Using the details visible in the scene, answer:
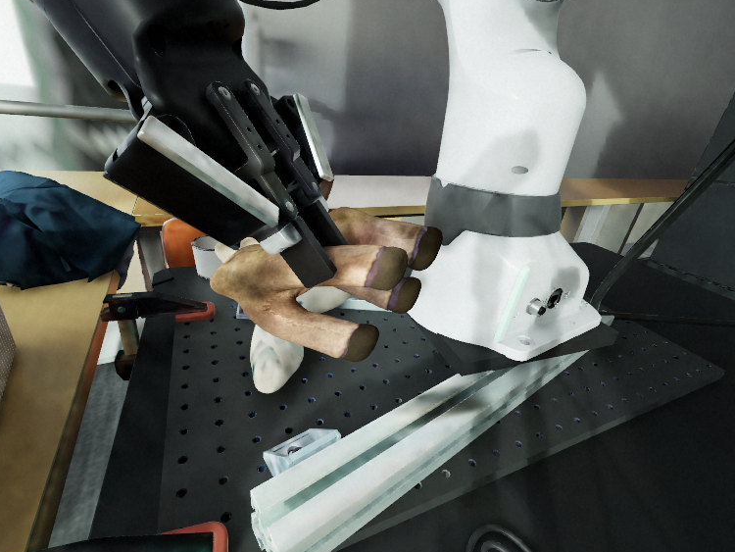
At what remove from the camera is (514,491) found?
10.39 inches

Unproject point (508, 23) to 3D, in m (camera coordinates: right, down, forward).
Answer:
(0.112, -0.201, 0.269)

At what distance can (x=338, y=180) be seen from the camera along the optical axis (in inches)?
52.72

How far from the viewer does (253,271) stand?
0.208 m

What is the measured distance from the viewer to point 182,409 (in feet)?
0.939

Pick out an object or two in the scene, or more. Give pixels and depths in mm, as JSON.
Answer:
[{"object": "dark blue cloth", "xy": [36, 217], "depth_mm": 451}]

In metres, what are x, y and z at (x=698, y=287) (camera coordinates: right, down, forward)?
(0.686, 0.025, 0.703)

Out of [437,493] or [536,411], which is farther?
[536,411]

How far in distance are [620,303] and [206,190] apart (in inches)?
27.13

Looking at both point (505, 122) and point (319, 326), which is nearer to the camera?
point (319, 326)

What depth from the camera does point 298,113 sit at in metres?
0.213

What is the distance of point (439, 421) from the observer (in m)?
0.252

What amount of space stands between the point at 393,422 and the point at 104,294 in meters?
0.450

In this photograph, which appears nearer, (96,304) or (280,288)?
(280,288)

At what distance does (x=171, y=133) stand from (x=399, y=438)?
0.233m

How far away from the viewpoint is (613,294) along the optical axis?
623 millimetres

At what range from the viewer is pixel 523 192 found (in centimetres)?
27.4

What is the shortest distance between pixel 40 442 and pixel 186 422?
0.118m
